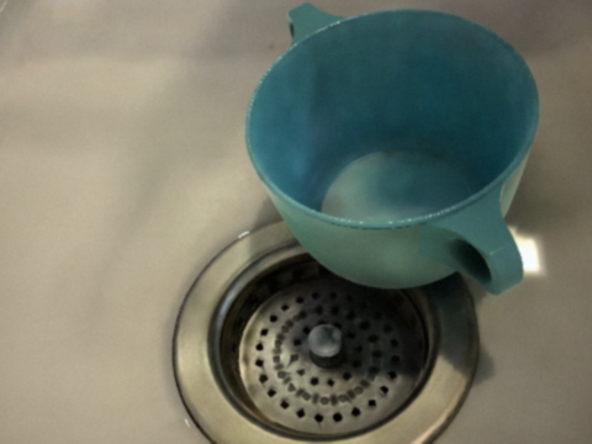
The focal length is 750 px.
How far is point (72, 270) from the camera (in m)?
0.324
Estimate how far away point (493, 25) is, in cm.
36.0
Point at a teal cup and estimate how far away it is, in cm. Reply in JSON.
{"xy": [343, 121], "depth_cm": 31.7}
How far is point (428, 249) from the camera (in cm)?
24.3
